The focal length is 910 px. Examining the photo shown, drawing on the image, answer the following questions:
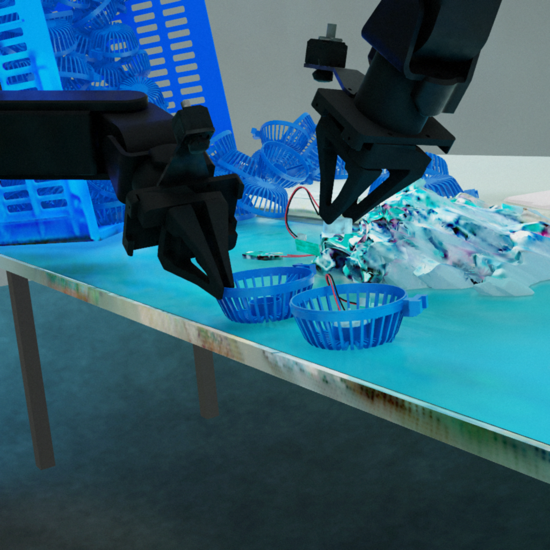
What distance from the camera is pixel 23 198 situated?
48.75 inches

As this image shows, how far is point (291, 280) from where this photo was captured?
0.781 meters

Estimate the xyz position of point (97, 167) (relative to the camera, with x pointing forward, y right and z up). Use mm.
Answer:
(879, -171, 103)

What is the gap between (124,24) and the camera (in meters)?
1.498

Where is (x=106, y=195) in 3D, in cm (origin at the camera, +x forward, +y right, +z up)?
(121.6, -22.5, 10.6)

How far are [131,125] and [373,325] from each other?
0.315 meters

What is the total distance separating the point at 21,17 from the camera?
1.157 m

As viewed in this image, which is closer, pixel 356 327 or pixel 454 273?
pixel 356 327

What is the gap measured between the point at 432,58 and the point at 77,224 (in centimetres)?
68.0

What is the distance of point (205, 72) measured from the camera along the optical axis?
60.44 inches

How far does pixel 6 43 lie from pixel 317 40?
1.945ft

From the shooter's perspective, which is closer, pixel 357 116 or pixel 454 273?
pixel 357 116

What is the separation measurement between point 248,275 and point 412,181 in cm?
17.1

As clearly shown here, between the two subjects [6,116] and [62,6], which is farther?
[62,6]

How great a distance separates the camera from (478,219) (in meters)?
0.877

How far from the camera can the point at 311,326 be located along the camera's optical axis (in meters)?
0.642

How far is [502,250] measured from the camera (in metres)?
0.847

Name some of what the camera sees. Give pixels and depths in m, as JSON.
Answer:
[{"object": "blue plastic crate", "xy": [220, 116], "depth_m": 1.547}, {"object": "blue fan grille", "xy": [266, 311], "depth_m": 0.725}]
